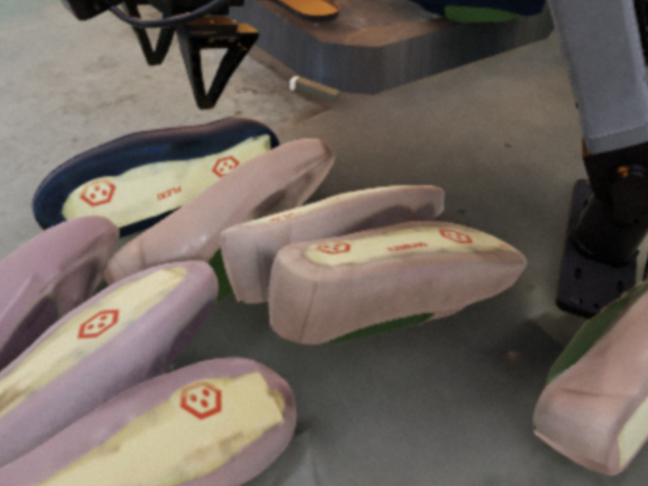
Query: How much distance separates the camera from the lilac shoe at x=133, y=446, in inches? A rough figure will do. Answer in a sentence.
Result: The lilac shoe at x=133, y=446 is at a depth of 14 inches.
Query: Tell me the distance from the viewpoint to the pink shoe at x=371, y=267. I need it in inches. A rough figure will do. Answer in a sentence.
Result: The camera is separated from the pink shoe at x=371, y=267 by 17 inches.
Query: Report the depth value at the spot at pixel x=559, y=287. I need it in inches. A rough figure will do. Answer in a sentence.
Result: The distance from the camera to the spot at pixel x=559, y=287 is 21 inches.
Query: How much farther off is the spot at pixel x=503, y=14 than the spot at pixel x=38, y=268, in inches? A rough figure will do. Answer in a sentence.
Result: From the camera, the spot at pixel x=503, y=14 is more distant than the spot at pixel x=38, y=268 by 14 inches.
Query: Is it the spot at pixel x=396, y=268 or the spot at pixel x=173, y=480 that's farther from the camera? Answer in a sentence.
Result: Out of the spot at pixel x=396, y=268 and the spot at pixel x=173, y=480, the one further from the camera is the spot at pixel x=396, y=268.
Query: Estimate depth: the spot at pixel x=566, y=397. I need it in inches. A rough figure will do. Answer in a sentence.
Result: The spot at pixel x=566, y=397 appears at a camera distance of 16 inches.
